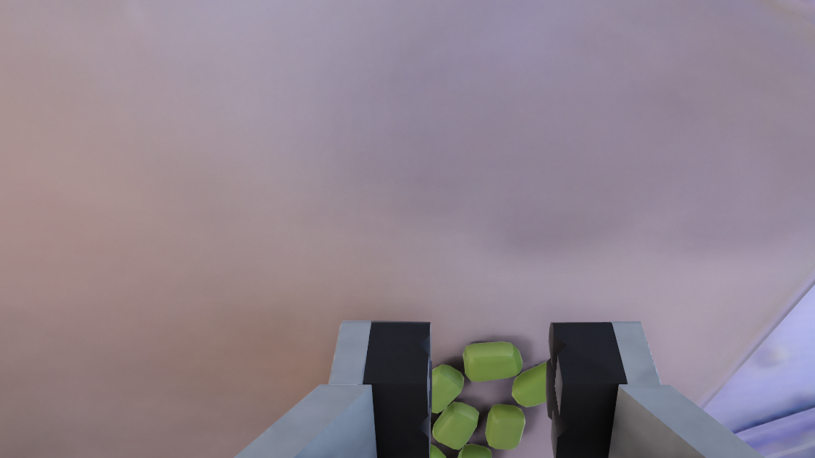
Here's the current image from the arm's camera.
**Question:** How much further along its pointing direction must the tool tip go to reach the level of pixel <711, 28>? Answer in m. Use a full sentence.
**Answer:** Along the gripper's pointing direction, pixel <711, 28> lies ahead of the fingertips by 0.026 m.

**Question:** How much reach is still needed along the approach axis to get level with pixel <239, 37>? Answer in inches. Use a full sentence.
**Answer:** The fingertips would draw level with pixel <239, 37> after a forward move of 1.0 in.

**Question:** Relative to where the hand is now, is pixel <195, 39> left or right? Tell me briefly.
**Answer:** In this image, pixel <195, 39> sits on the gripper's left.

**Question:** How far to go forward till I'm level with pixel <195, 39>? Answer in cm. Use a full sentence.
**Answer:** In the pointing direction, the distance still to close between the jaws and pixel <195, 39> is 2.6 cm.

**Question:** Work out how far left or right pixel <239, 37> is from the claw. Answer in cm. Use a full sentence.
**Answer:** The left-right offset of pixel <239, 37> with respect to the end effector is 4.2 cm left.

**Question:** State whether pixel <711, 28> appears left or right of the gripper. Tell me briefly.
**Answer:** Relative to my fingers, pixel <711, 28> is on my right.

